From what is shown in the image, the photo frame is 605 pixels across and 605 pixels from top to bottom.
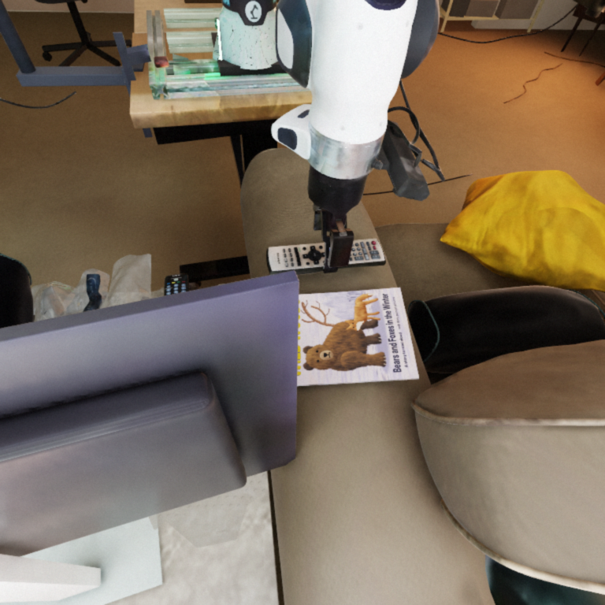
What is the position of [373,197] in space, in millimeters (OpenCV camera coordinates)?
(358, -533, 1850)

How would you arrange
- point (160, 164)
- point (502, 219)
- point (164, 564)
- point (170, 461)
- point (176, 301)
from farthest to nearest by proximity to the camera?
point (160, 164)
point (502, 219)
point (164, 564)
point (170, 461)
point (176, 301)

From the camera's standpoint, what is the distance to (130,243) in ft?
5.171

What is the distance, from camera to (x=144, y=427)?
219mm

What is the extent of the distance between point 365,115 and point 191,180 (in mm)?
1668

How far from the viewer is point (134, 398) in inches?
8.58

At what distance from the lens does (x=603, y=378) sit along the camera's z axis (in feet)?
1.376

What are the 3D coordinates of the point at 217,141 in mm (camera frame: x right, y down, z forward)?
(-477, -907, 2055)

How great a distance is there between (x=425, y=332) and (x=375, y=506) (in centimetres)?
38.8

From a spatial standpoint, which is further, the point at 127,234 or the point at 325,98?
the point at 127,234

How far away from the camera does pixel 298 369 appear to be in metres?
0.496

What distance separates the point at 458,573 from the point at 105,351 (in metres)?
0.416

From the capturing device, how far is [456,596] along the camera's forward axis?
36.7 cm

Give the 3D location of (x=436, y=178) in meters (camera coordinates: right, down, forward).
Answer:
(0.726, -0.671, 1.972)

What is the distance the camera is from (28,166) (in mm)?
1834

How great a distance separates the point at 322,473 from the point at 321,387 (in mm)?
104

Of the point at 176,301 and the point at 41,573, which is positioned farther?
the point at 41,573

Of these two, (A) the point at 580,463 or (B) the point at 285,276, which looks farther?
(A) the point at 580,463

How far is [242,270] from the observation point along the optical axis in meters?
1.364

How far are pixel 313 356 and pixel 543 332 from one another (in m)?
0.500

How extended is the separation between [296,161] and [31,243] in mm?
1369

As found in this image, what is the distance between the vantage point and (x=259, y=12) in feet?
2.576

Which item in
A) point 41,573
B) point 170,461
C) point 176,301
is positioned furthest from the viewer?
point 41,573
